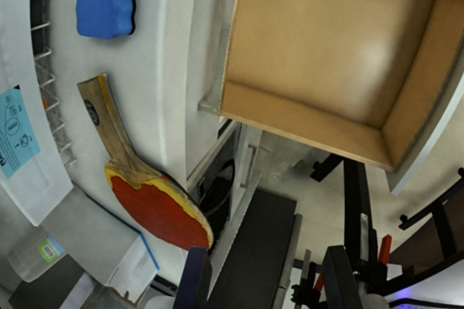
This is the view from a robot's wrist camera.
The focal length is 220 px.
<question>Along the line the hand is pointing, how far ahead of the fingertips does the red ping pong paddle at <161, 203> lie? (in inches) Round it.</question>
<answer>4</answer>
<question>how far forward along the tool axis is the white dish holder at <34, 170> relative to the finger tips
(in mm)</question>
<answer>71</answer>
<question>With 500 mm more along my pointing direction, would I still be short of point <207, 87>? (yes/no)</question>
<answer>no</answer>
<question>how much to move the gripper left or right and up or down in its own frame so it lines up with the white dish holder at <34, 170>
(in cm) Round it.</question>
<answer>left 29; down 2</answer>
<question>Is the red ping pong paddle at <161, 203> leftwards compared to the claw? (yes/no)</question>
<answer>yes</answer>
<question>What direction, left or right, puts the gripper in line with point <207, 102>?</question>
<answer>left</answer>
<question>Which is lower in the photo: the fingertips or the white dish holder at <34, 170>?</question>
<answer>the fingertips</answer>
